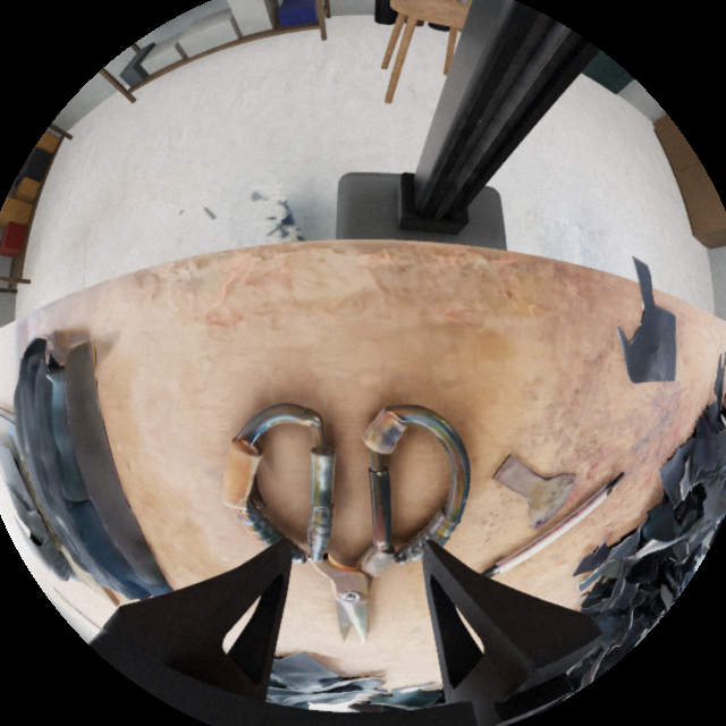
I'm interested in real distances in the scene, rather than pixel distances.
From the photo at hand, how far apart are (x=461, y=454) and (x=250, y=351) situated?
4.48 inches

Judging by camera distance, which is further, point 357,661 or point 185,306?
point 357,661

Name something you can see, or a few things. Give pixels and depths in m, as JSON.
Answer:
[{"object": "flat axe-head shaped scrap", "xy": [522, 478], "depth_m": 0.132}, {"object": "white marker", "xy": [538, 546], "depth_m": 0.131}, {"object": "dark pronged flat scrap", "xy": [658, 338], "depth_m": 0.123}, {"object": "narrow strip", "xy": [59, 393], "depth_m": 0.111}, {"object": "scissors", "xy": [394, 416], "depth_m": 0.116}, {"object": "long dark strip", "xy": [109, 501], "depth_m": 0.129}]

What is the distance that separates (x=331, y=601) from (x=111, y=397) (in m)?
0.215

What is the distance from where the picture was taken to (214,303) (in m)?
0.125

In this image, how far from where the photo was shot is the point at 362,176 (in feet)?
1.956

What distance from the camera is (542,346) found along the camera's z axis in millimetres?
126

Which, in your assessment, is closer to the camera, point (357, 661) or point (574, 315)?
point (574, 315)

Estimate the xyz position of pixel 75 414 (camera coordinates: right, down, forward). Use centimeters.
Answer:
(-21.5, 3.9, 11.8)

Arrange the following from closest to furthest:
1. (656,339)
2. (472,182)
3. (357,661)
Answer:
(656,339) < (357,661) < (472,182)

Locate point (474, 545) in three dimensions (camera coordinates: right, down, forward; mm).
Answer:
(73, 119, 138)

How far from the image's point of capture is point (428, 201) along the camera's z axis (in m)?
0.445

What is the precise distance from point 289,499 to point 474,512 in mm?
108

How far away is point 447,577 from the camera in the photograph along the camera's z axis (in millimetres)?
62

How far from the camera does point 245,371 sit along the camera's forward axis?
128 millimetres

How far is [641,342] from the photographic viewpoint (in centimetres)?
12.4

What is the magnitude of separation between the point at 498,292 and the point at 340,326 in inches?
3.23

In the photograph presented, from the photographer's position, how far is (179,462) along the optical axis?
133 millimetres
